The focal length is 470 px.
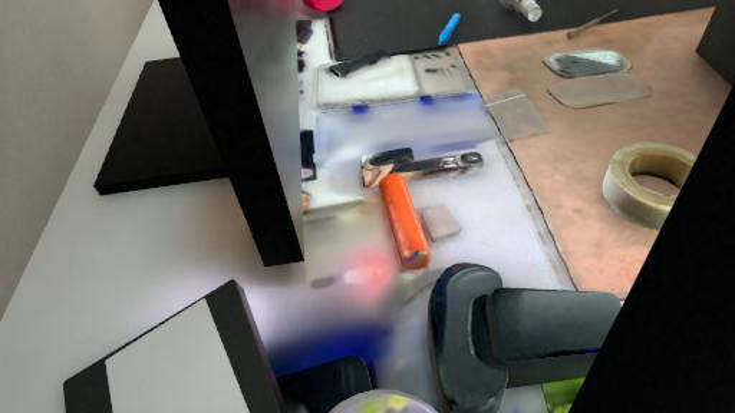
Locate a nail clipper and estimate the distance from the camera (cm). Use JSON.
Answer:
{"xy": [382, 161], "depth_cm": 32.6}

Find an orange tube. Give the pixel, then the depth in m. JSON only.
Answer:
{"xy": [401, 207], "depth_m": 0.285}

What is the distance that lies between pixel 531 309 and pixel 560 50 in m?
0.294

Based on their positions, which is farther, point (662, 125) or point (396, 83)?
point (396, 83)

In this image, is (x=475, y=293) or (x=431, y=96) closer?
(x=475, y=293)

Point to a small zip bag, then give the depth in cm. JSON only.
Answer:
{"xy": [513, 103], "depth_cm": 37.0}

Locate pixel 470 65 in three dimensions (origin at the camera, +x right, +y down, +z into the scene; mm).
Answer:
(91, -126, 417)

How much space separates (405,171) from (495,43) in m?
0.199

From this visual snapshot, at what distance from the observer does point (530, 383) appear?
8.55 inches

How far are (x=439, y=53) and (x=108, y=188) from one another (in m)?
0.302

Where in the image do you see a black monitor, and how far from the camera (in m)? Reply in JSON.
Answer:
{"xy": [237, 122], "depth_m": 0.190}

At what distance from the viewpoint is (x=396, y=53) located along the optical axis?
444 millimetres

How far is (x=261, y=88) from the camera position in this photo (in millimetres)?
200

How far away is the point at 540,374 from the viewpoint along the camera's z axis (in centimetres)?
21.1

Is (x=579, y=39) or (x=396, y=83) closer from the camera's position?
(x=396, y=83)

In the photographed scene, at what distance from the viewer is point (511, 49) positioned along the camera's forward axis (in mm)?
430

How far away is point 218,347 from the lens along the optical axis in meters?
0.219

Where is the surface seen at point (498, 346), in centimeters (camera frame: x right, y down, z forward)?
(5.7, 6.1, 20.5)

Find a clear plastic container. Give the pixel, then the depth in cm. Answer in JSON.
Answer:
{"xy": [595, 91], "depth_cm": 37.1}

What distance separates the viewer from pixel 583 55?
1.337 feet

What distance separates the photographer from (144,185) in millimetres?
339

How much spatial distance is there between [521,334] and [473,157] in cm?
15.0
